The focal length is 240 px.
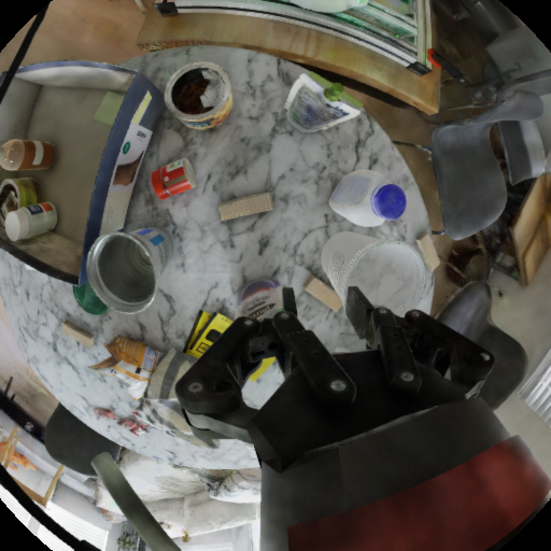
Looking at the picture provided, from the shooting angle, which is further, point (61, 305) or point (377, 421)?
point (61, 305)

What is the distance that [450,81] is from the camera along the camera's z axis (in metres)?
0.30

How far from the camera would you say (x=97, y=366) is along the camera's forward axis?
33.3cm

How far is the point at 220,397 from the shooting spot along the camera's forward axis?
0.234 ft

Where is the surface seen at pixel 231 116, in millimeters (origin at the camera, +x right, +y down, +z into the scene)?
(-63, -228, 297)

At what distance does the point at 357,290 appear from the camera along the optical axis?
15.7 cm

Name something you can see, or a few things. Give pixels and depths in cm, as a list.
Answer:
- chair [463, 207]: 69.3 cm
- white bottle [347, 201]: 28.7 cm
- round container [124, 290]: 27.9 cm
- orange label open can [216, 90]: 25.9 cm
- wooden block [224, 210]: 33.0 cm
- sauce bottle [31, 157]: 20.7 cm

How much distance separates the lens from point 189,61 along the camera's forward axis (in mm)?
253

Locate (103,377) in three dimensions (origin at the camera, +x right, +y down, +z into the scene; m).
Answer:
(-0.393, 0.233, 0.428)

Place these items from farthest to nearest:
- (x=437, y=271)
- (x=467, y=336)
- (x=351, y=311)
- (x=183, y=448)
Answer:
1. (x=437, y=271)
2. (x=467, y=336)
3. (x=183, y=448)
4. (x=351, y=311)

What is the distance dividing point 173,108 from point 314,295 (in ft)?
1.13

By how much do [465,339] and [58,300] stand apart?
1.948ft

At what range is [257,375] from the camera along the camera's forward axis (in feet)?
1.50

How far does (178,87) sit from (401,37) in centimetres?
40.5

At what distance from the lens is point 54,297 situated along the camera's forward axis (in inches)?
13.83

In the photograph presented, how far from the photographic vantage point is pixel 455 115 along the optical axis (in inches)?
37.90

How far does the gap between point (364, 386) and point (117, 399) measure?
0.62 m

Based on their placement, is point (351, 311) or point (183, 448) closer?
point (351, 311)
